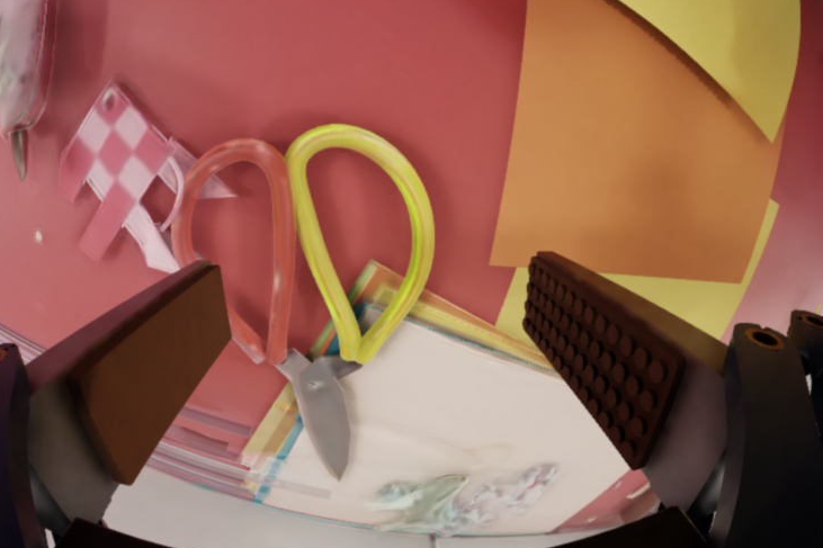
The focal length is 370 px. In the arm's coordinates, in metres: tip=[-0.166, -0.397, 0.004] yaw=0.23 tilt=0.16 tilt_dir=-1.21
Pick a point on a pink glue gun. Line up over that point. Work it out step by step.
Pink glue gun: at (23, 61)
Spot straight below the gripper: (371, 217)
Error right in the image ≈ -0.143 m
Error up in the image ≈ 0.090 m
Image right, in the arm's axes = (cos(yaw), sin(yaw)) = (cos(0.23), sin(0.23)) = (0.974, 0.228)
Image up, in the arm's axes = (-sin(yaw), cos(yaw)) = (-0.228, 0.974)
Move = error right × image right + error up × image up = -0.143 × (0.974, 0.228) + 0.090 × (-0.228, 0.974) = (-0.160, 0.055) m
Goal = tip + move = (-0.166, -0.397) + (-0.160, 0.055) = (-0.326, -0.342) m
Distance to move = √((-0.160)² + 0.055²) = 0.169 m
Lined up already (within 0.02 m)? 0.169 ≥ 0.02, so no
